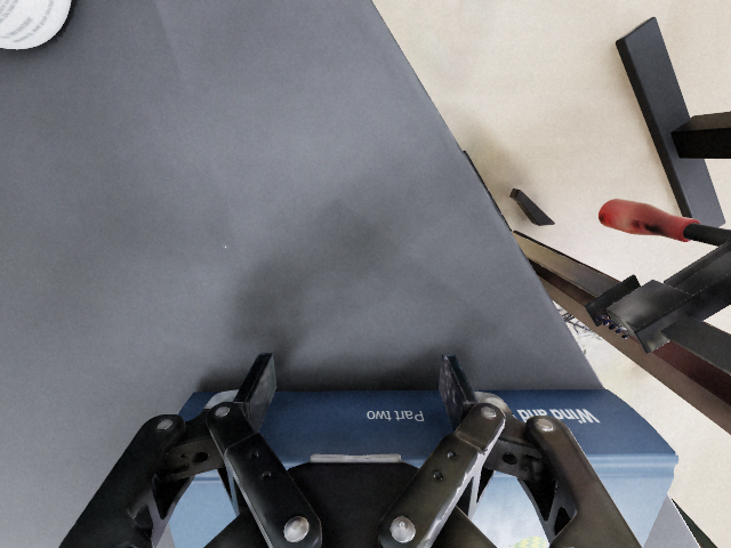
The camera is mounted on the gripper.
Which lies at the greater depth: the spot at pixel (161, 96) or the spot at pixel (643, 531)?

the spot at pixel (643, 531)

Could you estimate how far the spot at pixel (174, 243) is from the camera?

0.156 m

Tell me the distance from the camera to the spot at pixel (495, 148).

0.834 m

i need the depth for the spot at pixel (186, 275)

0.161 m

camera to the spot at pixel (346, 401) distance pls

0.175 m

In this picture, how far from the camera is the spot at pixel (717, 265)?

0.200 m

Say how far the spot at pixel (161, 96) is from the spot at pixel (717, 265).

0.315 m

